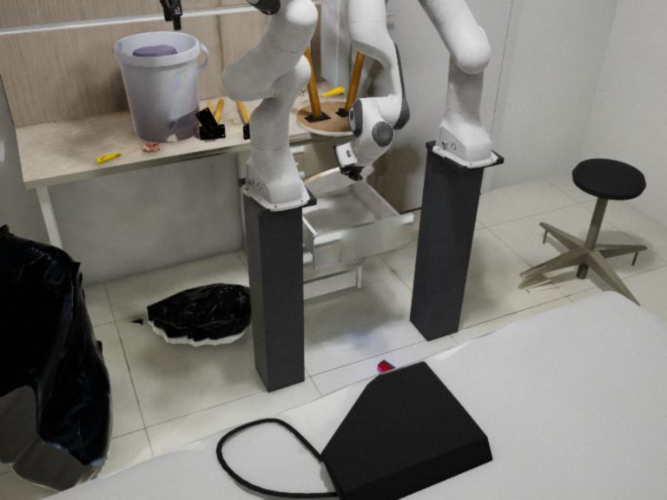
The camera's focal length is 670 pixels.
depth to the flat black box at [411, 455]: 1.38 m
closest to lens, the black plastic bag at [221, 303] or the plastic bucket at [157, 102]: the plastic bucket
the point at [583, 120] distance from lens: 3.62 m
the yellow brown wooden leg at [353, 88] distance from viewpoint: 2.38 m
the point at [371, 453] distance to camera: 1.39 m
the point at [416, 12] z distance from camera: 2.83 m
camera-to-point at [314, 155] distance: 2.40 m
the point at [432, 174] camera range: 2.27 m
